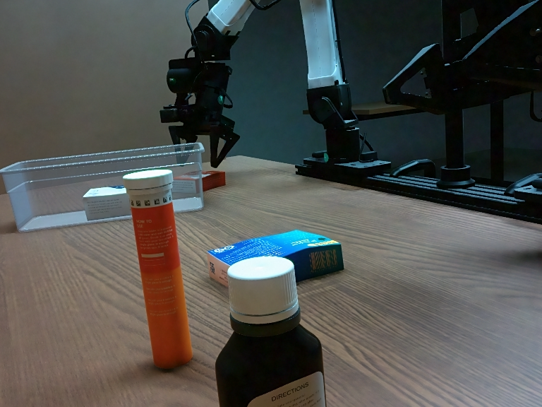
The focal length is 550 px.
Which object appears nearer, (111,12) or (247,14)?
(247,14)

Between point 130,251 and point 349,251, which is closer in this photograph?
point 349,251

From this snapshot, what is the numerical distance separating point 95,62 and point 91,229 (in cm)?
64.4

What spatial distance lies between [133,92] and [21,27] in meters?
0.286

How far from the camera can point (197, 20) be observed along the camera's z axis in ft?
4.688

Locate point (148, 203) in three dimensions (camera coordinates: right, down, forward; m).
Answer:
(-0.080, 0.000, 0.358)

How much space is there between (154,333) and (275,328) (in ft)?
0.591

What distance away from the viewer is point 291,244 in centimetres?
54.6

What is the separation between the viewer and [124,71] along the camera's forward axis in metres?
1.356

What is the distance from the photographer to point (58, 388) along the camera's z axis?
372 mm

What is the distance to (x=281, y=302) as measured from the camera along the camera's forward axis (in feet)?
0.739

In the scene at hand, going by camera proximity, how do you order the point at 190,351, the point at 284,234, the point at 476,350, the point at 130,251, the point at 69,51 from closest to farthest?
the point at 476,350 → the point at 190,351 → the point at 284,234 → the point at 130,251 → the point at 69,51

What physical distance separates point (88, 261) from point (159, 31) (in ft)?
2.904

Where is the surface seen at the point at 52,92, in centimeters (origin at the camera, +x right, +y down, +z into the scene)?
(-51.3, -26.1, 128.3)

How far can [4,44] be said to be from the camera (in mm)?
1224

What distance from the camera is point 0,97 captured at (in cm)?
123.3

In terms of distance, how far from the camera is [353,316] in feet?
1.446

